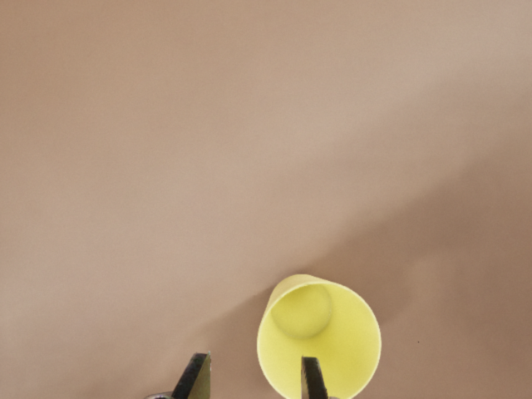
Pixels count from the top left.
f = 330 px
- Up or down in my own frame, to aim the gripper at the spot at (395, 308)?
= down
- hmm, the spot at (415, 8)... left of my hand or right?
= right
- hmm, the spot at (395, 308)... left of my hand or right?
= right
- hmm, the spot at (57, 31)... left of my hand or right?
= left
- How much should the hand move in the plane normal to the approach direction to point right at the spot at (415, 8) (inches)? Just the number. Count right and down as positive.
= (5.3, -10.0)
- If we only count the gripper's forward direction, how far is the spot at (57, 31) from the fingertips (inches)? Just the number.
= 5.5
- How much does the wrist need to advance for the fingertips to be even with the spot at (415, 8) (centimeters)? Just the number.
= 15.9
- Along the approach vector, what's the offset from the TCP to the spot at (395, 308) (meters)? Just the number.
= 0.148
